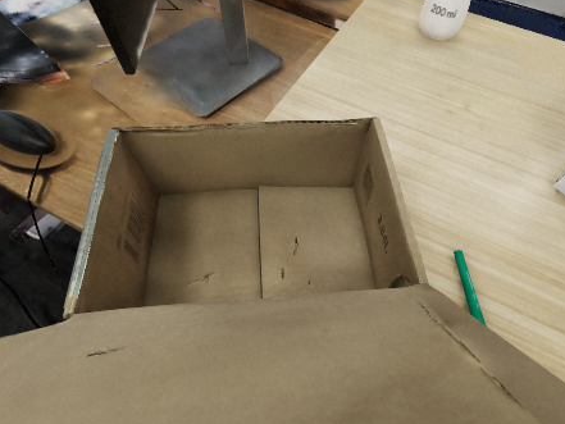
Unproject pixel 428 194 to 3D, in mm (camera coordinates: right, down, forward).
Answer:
(172, -21, 388)

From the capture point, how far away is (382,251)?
291 millimetres

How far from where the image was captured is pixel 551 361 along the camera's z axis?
0.290 metres

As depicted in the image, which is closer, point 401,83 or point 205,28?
point 401,83

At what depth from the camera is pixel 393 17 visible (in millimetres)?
580

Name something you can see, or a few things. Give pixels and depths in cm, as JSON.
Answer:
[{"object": "computer monitor", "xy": [188, 58], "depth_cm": 64.8}, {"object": "computer mouse", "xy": [5, 123], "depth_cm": 52.3}, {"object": "white container", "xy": [436, 19], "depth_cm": 51.9}]

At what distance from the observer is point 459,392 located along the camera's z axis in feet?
0.407

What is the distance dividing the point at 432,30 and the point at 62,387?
0.627m

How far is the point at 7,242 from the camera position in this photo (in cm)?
127.8

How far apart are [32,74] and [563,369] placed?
2.691 ft

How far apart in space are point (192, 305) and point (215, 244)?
13.7 cm

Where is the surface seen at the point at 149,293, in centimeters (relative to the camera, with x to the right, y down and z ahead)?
(-12.2, 7.7, 32.5)

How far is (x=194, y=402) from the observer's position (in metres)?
0.129

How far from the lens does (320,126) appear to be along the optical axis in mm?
301

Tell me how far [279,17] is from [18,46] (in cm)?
47.9

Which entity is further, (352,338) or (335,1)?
(335,1)

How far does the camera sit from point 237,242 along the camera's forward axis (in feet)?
1.139
